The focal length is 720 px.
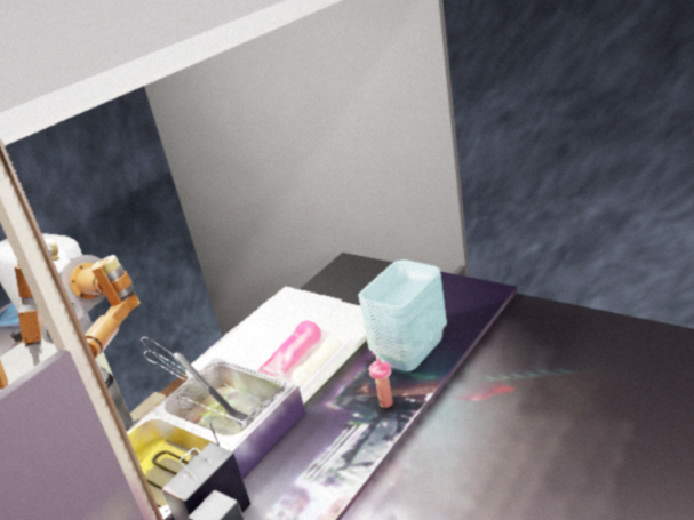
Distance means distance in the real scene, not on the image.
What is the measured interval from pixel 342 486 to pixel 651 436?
2.786 ft

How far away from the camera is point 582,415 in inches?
81.23

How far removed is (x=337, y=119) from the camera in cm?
286.8

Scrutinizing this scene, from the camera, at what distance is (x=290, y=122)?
3.024 m

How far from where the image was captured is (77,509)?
5.000 ft

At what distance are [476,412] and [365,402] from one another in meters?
0.337

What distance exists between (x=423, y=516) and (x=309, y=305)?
103.4cm

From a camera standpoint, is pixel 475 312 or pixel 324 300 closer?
pixel 475 312

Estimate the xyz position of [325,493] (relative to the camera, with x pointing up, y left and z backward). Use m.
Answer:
(-0.626, 0.058, -1.934)

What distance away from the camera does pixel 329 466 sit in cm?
201.5

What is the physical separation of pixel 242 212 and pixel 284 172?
1.349 ft

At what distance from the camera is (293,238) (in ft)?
11.099

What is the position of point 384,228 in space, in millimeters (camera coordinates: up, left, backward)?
(134, -158, -3013)

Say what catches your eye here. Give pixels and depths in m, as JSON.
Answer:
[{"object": "cream rounded stick", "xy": [314, 365], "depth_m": 2.323}, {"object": "fryer", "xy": [193, 500], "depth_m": 1.757}]

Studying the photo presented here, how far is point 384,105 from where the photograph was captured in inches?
106.43

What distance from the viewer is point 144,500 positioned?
172.3cm

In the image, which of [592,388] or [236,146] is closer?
[592,388]

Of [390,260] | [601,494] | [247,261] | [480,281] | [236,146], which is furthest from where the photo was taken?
[247,261]
